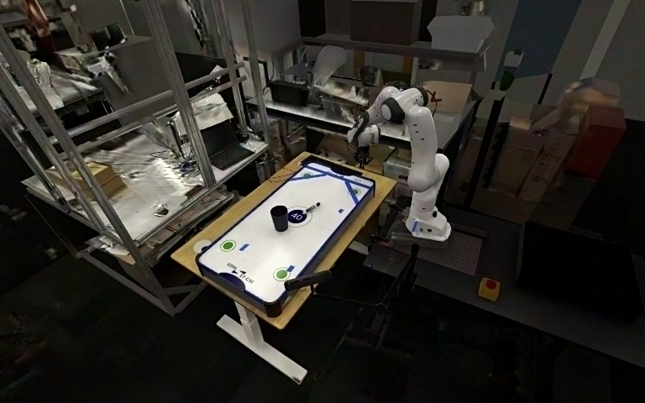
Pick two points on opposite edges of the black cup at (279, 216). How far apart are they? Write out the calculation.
True size ≈ 13.3 cm
Edge pixels: (279, 205), (279, 231)
Size in the image = 231 − 205 = 26 px
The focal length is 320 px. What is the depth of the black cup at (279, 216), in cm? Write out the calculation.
Distance = focal length × true size ÷ size in the image = 320 × 13.3 ÷ 26 = 163.7 cm
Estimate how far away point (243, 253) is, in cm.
155.9
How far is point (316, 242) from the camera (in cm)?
160.2
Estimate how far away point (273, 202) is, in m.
1.852
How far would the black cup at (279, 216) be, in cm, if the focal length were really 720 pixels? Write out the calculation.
Distance = focal length × true size ÷ size in the image = 720 × 13.3 ÷ 26 = 368.3 cm
